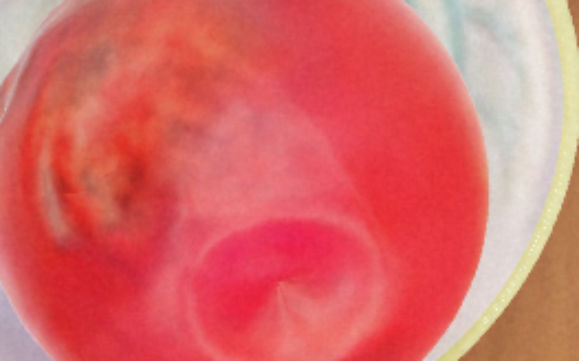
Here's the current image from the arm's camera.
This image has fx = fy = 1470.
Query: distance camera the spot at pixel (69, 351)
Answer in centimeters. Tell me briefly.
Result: That's 21.1 cm.
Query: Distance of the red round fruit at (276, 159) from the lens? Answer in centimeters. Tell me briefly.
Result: The red round fruit at (276, 159) sits about 19.5 cm away.
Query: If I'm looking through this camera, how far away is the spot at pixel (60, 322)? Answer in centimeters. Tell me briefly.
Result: About 20.8 cm.
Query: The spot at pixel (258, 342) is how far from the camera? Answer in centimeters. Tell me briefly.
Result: Maybe 20.5 cm.
